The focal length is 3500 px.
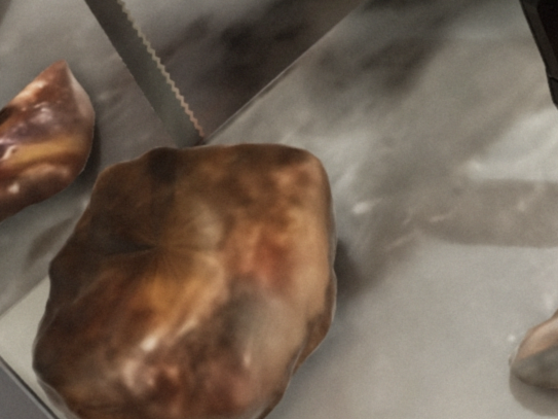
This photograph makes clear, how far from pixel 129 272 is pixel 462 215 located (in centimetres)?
16.0

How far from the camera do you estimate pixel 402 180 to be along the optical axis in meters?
1.660

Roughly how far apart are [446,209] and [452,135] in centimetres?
4.2

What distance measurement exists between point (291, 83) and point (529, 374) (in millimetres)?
229

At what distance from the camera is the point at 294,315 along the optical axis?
1.592m

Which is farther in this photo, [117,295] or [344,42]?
[344,42]

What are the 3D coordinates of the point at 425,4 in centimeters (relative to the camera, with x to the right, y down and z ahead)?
(7.2, -10.0, 171.5)

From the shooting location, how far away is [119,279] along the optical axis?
1.602 meters

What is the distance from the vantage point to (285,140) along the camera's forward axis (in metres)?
1.698

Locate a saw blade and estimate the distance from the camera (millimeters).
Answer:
(137,43), 1655 millimeters

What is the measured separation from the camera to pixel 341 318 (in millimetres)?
1627

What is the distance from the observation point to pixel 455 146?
1660mm

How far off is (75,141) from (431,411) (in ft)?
0.830

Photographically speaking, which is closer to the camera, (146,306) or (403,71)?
(146,306)

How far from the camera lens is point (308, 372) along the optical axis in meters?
1.617

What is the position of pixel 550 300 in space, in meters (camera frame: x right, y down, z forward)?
(0.123, 0.041, 1.592)

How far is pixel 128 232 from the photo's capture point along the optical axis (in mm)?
1618
